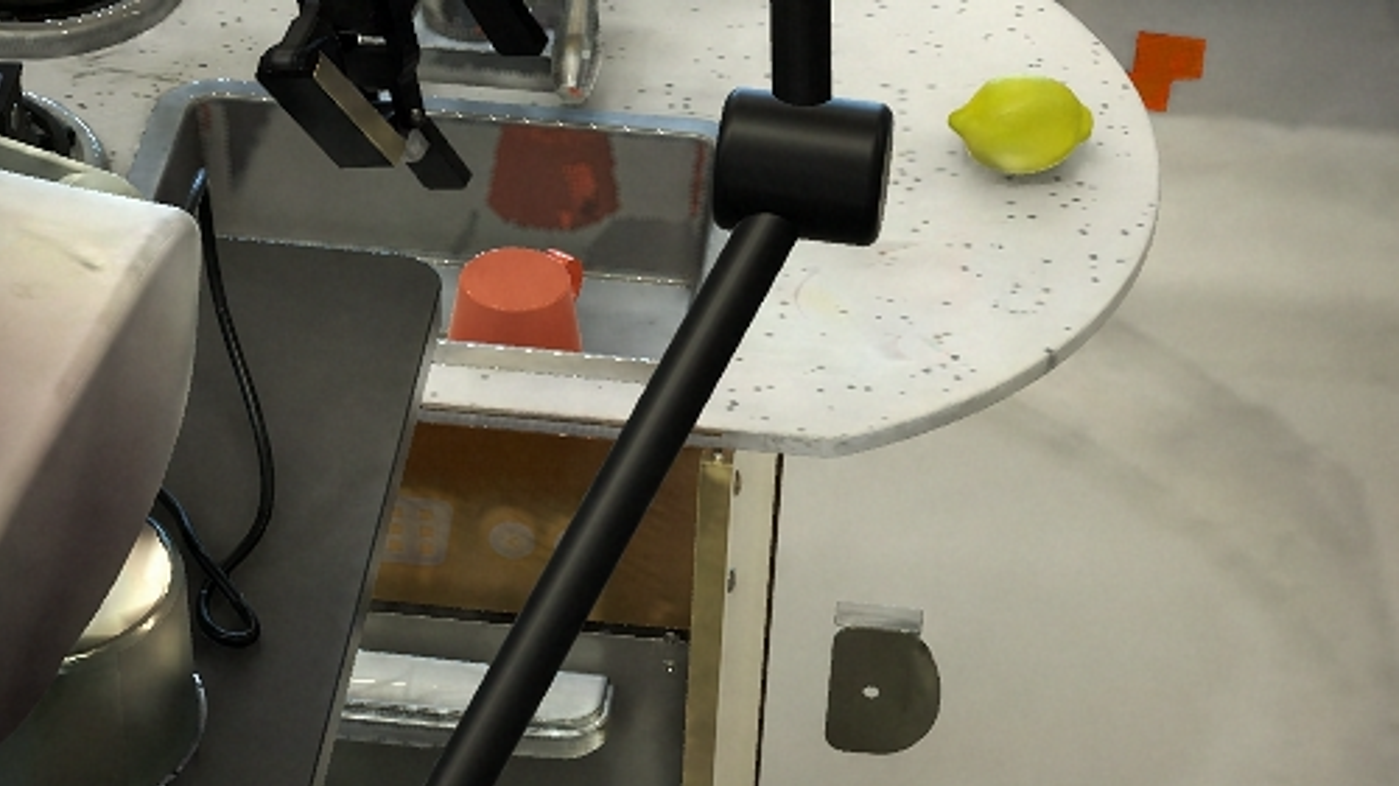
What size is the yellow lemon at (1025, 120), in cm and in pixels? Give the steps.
Actual size ≈ 4.7 cm
Opposite edges: (979, 162), (1066, 83)
Apparent size = √((1066 - 979)² + (162 - 83)²) = 118 px
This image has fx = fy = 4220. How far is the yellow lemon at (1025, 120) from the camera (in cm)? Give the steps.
Depth = focal length · actual size / apparent size = 4220 · 4.7 / 118 = 168.1 cm
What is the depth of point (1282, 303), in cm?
263.4
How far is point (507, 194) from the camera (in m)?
1.779
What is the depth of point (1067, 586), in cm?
241.3
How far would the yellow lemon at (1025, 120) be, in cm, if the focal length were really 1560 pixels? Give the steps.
Depth = focal length · actual size / apparent size = 1560 · 4.7 / 118 = 62.1 cm
